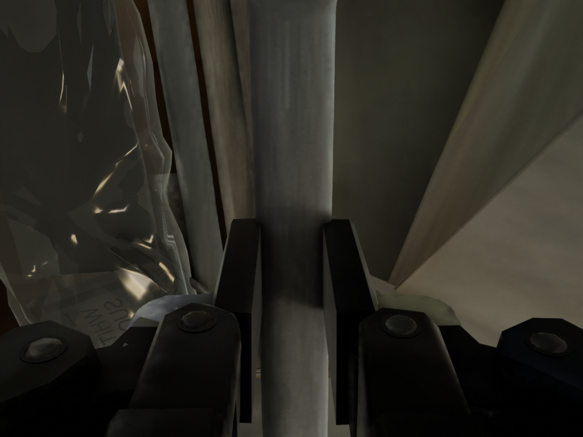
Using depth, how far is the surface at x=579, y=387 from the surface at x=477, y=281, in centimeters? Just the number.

27.7

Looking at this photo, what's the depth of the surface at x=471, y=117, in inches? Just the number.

17.2

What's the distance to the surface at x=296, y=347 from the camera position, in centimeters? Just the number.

13.4

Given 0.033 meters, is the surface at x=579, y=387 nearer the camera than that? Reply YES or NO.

NO

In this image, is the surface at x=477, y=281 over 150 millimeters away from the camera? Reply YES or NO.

YES

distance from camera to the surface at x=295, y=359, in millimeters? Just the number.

136

